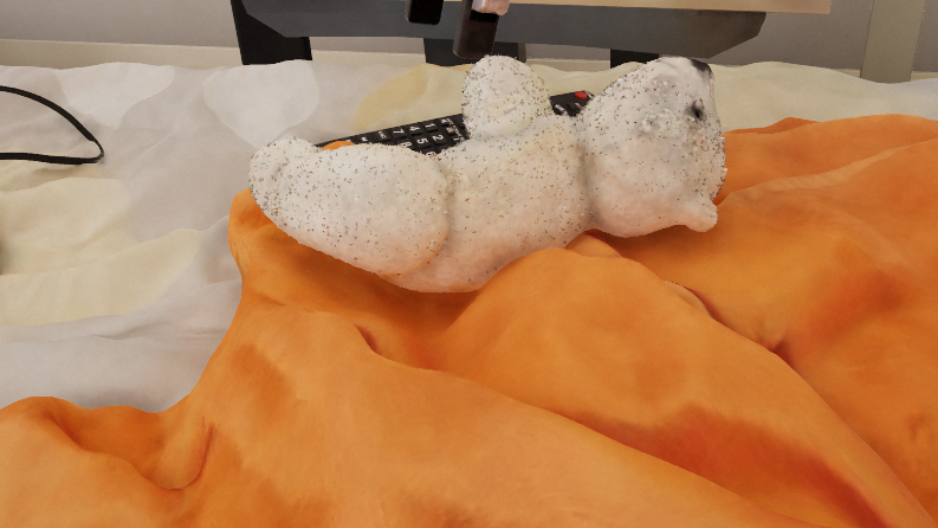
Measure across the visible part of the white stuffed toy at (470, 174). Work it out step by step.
Actual size: about 17.7 cm
Edges: (275, 224), (719, 112)
Size in the image = sqrt((719 - 275)^2 + (224 - 112)^2) = 458 px
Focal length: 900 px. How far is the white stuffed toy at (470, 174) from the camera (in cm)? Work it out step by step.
Depth = focal length * actual size / size in the image = 900 * 17.7 / 458 = 34.8 cm
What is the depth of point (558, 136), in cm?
35.0
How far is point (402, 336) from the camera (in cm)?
30.6
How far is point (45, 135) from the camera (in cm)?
66.3
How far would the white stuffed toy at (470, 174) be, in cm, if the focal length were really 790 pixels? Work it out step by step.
Depth = focal length * actual size / size in the image = 790 * 17.7 / 458 = 30.5 cm
